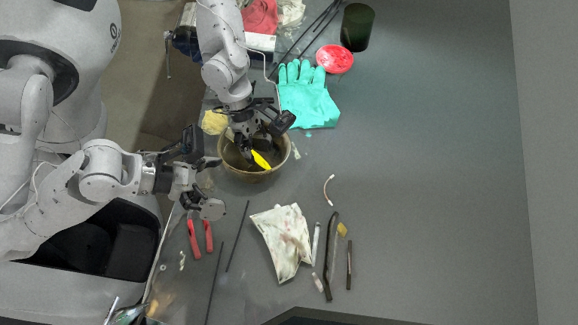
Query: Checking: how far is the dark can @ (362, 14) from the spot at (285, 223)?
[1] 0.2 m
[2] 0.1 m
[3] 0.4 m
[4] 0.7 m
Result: 4
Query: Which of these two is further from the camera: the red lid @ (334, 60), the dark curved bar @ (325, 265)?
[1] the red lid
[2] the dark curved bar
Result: 1
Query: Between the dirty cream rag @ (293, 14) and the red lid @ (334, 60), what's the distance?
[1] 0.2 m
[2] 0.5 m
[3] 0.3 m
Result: 1
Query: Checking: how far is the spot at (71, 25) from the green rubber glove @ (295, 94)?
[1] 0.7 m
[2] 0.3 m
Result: 1
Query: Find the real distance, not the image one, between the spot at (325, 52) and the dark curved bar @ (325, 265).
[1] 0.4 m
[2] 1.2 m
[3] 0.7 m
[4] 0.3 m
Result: 3
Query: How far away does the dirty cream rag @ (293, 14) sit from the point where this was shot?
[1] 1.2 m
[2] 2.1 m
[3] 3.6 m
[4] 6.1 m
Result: 2
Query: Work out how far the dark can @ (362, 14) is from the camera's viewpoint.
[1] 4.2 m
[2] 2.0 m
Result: 2
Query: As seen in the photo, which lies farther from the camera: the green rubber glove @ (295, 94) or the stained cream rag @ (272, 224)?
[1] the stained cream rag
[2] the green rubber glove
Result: 2
